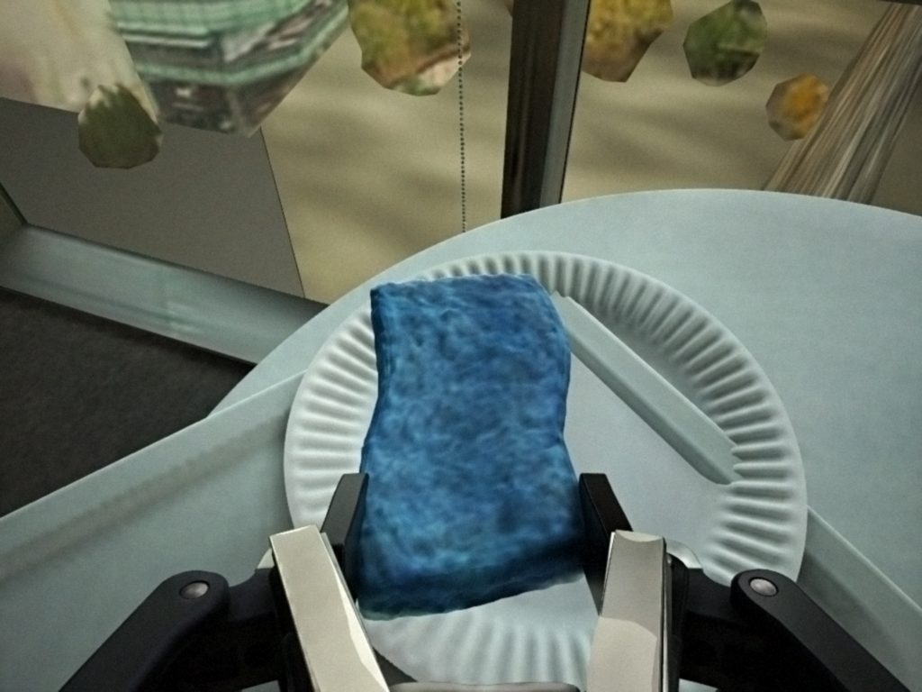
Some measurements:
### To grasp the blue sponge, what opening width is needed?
Probably around 58 millimeters.

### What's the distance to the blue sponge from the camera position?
Its depth is about 189 millimeters.

